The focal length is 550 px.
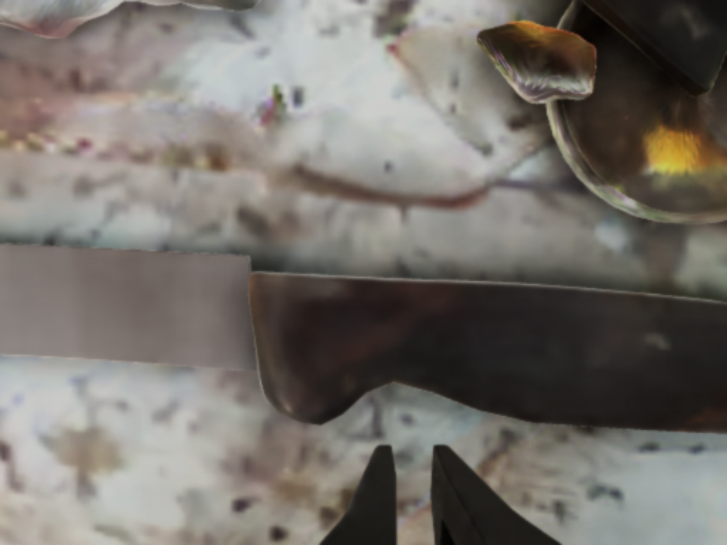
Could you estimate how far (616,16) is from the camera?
0.126 meters

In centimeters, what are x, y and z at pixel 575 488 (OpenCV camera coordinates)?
(5.8, 5.9, 15.0)

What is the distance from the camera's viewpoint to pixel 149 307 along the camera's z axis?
14.1 cm

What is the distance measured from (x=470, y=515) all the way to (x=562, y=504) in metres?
0.084

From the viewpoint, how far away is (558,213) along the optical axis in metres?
0.146

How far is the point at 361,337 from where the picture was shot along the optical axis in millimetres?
131

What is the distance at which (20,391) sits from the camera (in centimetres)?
14.8

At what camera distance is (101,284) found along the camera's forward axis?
14.1cm

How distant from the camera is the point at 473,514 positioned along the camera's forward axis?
0.081m

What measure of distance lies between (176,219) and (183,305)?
0.023 metres

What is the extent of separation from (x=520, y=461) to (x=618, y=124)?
0.303 ft

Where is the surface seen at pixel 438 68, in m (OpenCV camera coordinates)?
(0.019, -0.053, 0.144)

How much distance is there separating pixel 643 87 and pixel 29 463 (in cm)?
18.9

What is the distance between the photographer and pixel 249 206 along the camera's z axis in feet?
0.477
